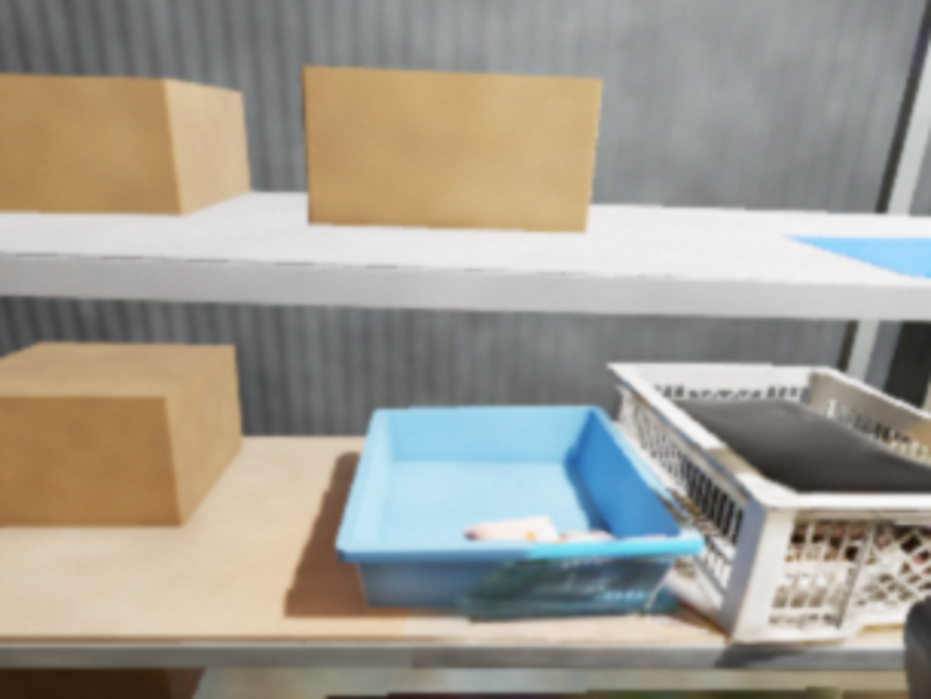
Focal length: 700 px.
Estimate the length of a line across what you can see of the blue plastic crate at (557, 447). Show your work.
Real span ≈ 32.8 cm
Edge pixels: (348, 505), (680, 509)
Span in the image = √((680 - 348)² + (509 - 505)²) = 332 px
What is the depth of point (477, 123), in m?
0.663
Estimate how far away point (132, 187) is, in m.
0.673
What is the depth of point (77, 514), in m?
0.815
